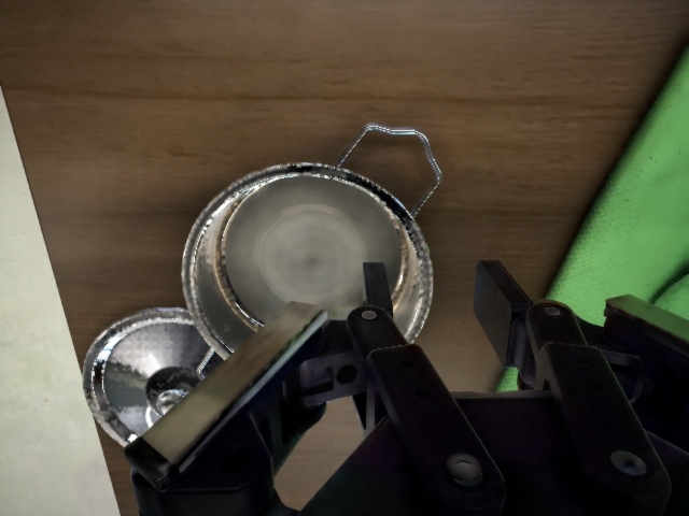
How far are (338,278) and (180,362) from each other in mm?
90

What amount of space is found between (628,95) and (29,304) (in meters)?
1.169

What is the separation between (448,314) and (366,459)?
0.146 meters

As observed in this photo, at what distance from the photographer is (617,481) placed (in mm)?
69

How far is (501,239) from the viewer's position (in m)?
0.206

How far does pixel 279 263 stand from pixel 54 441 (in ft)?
4.155

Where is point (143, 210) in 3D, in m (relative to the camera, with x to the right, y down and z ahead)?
(-0.088, -0.021, 0.203)

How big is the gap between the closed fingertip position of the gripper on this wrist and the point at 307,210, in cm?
6.3

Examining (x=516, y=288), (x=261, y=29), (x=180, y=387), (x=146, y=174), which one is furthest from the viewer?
(x=180, y=387)

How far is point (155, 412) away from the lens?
0.786 feet

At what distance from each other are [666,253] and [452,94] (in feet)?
0.387

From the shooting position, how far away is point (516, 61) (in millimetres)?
179

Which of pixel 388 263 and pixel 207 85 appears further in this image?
pixel 388 263

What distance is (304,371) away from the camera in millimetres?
118

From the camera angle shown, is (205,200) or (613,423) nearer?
(613,423)

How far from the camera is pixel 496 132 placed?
0.620ft

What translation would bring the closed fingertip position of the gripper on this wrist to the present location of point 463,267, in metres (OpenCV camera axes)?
(0.023, -0.005, 0.039)

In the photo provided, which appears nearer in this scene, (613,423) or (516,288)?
(613,423)

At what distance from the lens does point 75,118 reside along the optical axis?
0.189 m

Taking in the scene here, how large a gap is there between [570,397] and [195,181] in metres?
0.164

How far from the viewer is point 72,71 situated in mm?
182

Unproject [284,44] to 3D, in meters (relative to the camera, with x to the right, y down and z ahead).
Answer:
(-0.023, -0.082, 0.178)

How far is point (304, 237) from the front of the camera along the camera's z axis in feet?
0.675

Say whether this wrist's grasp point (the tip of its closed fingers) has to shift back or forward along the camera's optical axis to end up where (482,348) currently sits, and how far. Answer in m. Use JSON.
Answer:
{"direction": "forward", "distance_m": 0.055}

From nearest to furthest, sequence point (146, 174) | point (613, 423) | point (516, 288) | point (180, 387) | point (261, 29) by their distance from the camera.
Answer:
point (613, 423), point (516, 288), point (261, 29), point (146, 174), point (180, 387)

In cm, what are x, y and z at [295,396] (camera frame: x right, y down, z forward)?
(-1.3, 3.6, 12.2)

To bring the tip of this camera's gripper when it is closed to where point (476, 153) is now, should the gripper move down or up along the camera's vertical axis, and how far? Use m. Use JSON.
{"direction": "up", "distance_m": 0.053}
